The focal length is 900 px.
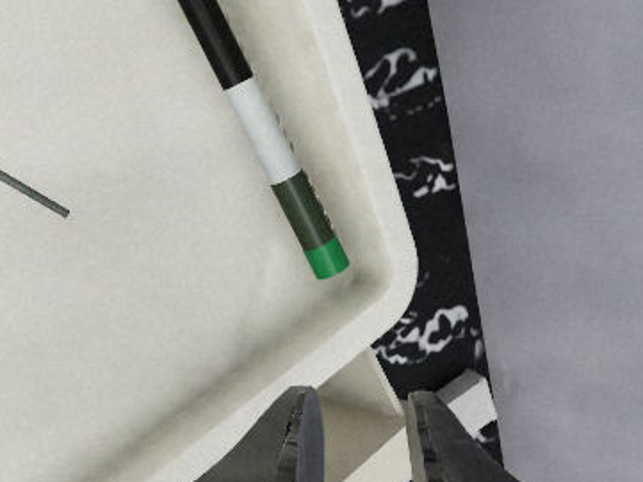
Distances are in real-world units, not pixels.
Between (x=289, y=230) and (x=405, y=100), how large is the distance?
0.33 m

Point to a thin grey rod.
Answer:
[32,192]

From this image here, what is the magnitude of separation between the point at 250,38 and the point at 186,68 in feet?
0.06

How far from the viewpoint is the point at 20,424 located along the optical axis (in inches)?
8.23

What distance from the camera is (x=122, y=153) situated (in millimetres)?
224

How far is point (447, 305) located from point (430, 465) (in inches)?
18.97

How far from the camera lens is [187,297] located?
23.2cm

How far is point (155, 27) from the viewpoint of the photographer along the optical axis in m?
0.23

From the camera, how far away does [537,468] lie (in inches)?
23.60

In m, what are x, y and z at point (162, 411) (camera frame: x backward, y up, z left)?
(-0.227, -0.044, 0.040)

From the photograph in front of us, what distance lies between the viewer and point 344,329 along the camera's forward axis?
0.782ft

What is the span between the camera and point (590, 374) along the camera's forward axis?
53.4cm

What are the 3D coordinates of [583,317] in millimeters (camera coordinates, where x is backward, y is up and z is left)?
(-528, -46, -156)

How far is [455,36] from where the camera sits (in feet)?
1.83

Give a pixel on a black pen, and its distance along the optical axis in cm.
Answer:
(275, 155), 23.9 cm
